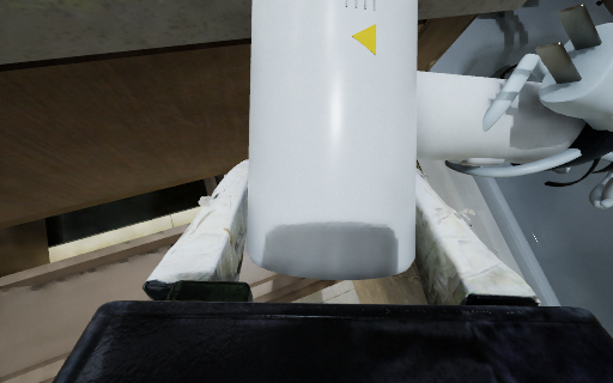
Q: Does the white hair dryer located at x=350, y=133 appear closer to the camera than the surface at x=101, y=281 in this picture?
A: yep
Q: camera to the surface at x=254, y=104 distance pls
(in mm)
A: 91 millimeters
Q: Tell me how far it is between the surface at x=91, y=4 and the white hair dryer located at x=350, y=133. (in mm)
A: 156 millimeters
Q: depth of the surface at x=540, y=144
(in mm)
A: 107 millimeters
Q: Distance from camera to the surface at x=522, y=54 minus distance to the surface at x=91, y=4: what is it in mm?
A: 503 millimeters
Q: The surface at x=483, y=121 — depth in mm?
A: 99 millimeters
